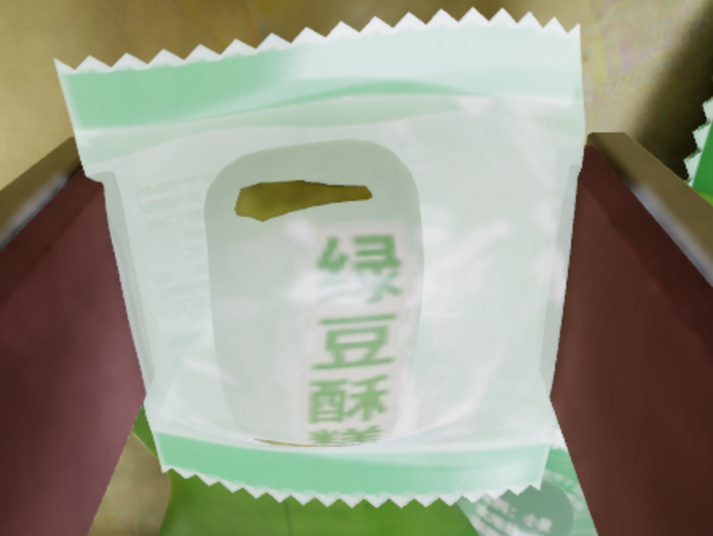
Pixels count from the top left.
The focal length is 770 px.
the spot at pixel (613, 82) z distance from camera: 9.8 centimeters
the spot at pixel (592, 39) observed depth: 9.6 centimeters
the spot at pixel (8, 157) z distance from camera: 10.1 centimeters
excess range of the spot at pixel (203, 506) relative to the spot at pixel (134, 383): 3.7 centimeters
the spot at pixel (98, 21) observed depth: 9.3 centimeters
